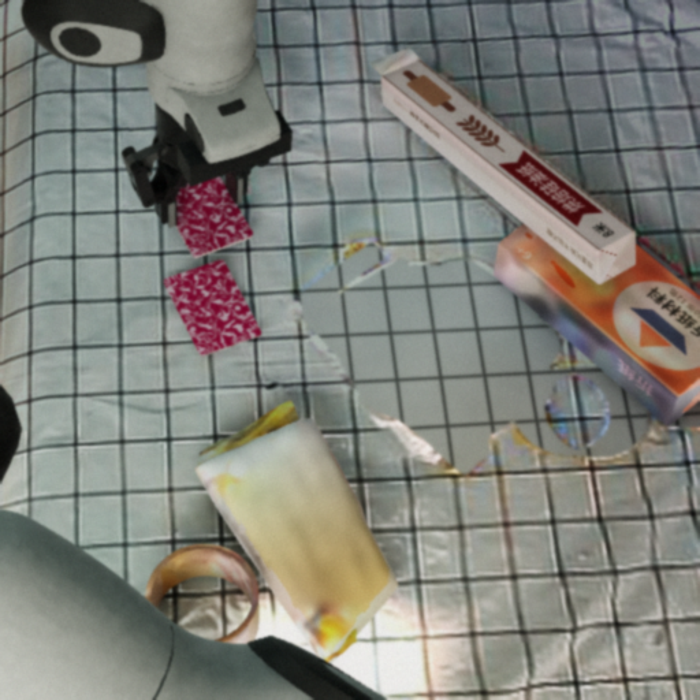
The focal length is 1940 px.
Query: How far is the crimson patterned slab at [197, 304] from me, looking through this camera? Round it. Tell me briefly.
Result: That's 1.7 metres.
Query: how far away is the spot at [481, 26] from the camera in this shot
Round it. Tell me briefly.
Result: Around 1.9 metres.
Query: If I'm looking through this camera, how far away is the long white box at [436, 118]? Round it. Tell me briefly.
Result: Approximately 1.7 metres.
Query: Between the crimson patterned slab at [197, 304] and the long white box at [436, 118], how far is it? Round it. Tell me briefly.
Result: Just about 0.3 metres.
Query: Is the spot at [19, 178] nearer than 3 metres to the camera or not? (yes/no)
Result: Yes
